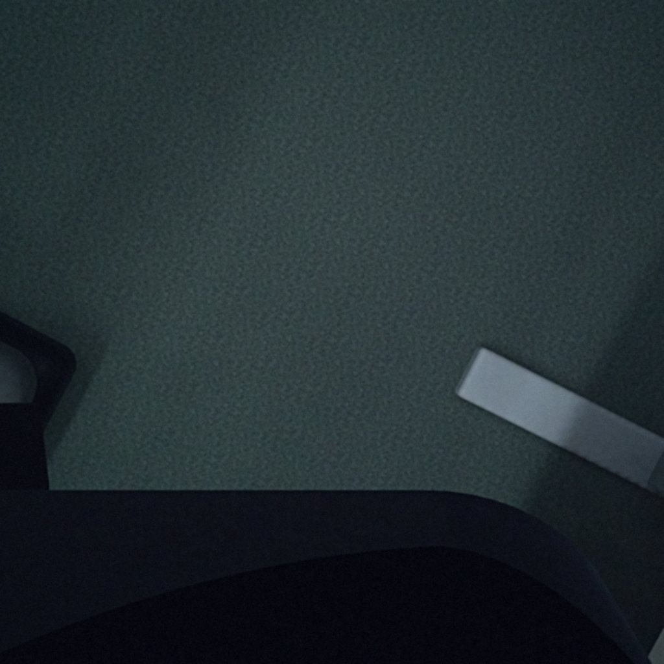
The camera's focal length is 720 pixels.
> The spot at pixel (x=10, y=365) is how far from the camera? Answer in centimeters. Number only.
67.3
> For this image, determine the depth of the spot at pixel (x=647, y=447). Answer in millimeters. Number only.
851
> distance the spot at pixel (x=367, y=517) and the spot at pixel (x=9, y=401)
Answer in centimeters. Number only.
71.8
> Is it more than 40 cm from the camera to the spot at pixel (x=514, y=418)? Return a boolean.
True
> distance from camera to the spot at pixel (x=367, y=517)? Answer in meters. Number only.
0.019
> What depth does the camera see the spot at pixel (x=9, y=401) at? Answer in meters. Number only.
0.669
